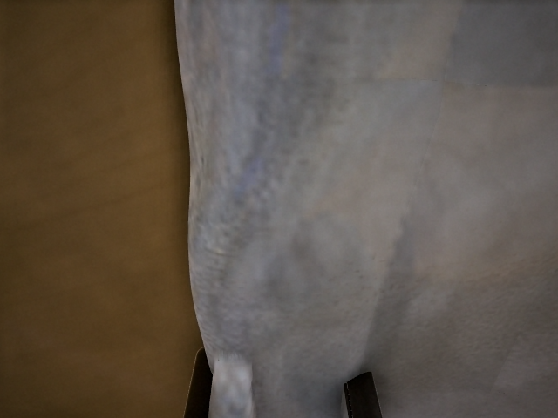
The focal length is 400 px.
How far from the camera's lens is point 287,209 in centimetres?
5.7

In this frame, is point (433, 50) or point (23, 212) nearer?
point (433, 50)

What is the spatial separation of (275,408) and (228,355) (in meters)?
0.020

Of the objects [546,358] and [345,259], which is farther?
[546,358]

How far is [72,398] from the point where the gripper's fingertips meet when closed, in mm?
66

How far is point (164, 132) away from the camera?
74mm

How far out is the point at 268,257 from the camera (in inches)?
2.52

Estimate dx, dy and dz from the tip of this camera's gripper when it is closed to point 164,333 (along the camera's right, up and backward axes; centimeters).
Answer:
(-3.1, 0.9, -0.1)

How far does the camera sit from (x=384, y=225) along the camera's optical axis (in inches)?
2.47

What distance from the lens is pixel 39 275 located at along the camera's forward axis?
9.3 cm

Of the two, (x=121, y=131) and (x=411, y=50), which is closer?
(x=411, y=50)

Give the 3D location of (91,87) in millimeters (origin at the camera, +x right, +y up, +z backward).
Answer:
(-33, 21, -70)

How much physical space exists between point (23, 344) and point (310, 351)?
7.9 centimetres

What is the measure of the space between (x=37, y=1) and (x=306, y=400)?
9.0 cm

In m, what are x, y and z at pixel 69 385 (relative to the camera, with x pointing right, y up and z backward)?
(-0.060, -0.051, -0.114)

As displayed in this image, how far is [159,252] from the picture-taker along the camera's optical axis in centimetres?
8.9

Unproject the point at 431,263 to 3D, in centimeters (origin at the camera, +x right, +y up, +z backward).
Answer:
(2.7, -1.0, -7.0)

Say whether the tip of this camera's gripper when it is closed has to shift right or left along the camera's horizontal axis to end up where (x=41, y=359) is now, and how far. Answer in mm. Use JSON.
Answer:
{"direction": "left", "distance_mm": 66}

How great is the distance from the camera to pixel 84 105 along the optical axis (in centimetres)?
7.2

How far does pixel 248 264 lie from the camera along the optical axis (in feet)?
0.214

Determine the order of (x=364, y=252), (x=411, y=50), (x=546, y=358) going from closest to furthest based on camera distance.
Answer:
(x=411, y=50)
(x=364, y=252)
(x=546, y=358)

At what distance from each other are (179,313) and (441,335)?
0.061 metres

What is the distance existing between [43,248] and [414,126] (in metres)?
0.082

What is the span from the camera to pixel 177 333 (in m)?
0.102

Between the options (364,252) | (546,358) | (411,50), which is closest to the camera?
(411,50)
